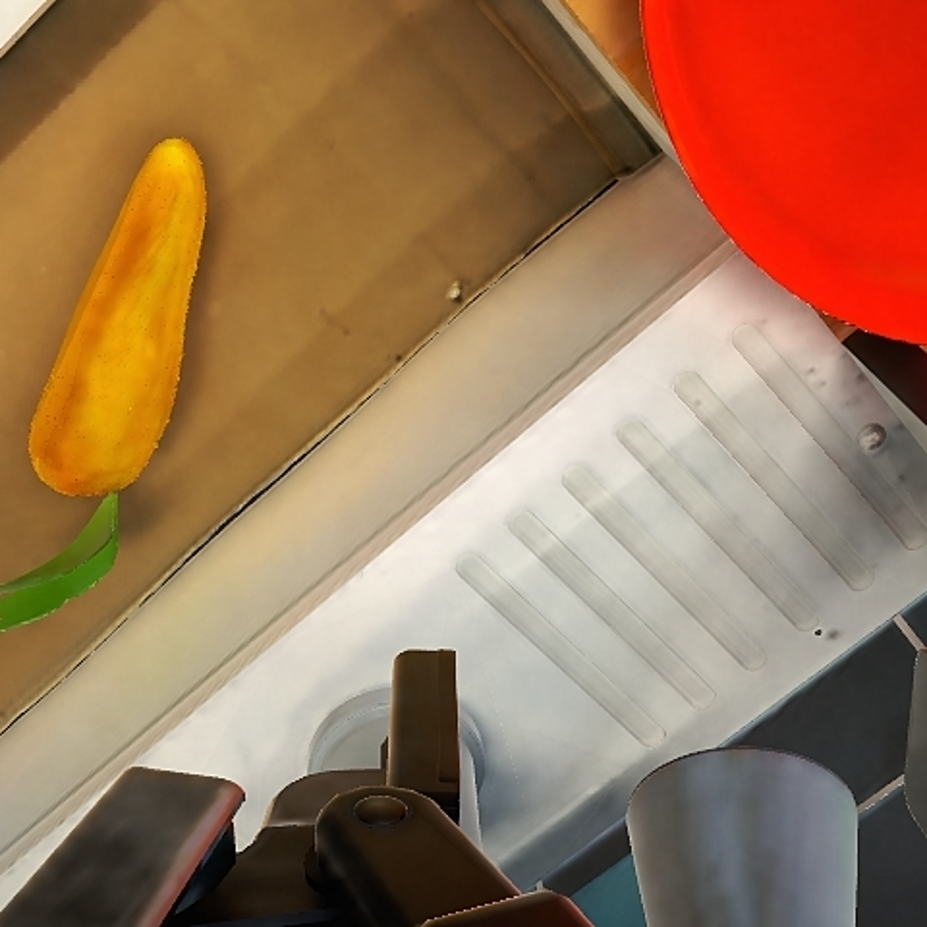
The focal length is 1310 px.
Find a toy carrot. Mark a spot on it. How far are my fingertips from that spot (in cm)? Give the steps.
Where the fingertips would meet: pixel (676, 705), depth ≈ 16.6 cm
Toy carrot: pixel (140, 277), depth ≈ 36.3 cm
Ahead = object depth − fingertip depth = 36.3 − 16.6 = 19.7 cm
Right of the fingertips ≈ -11.0 cm
Down from the fingertips ≈ -8.2 cm
Total distance = √(ahead² + right² + down²) = √(19.7² + (-11.0)² + (-8.2)²) = 24.0 cm
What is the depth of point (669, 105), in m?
0.277
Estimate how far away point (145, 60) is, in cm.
36.3
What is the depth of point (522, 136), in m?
0.391
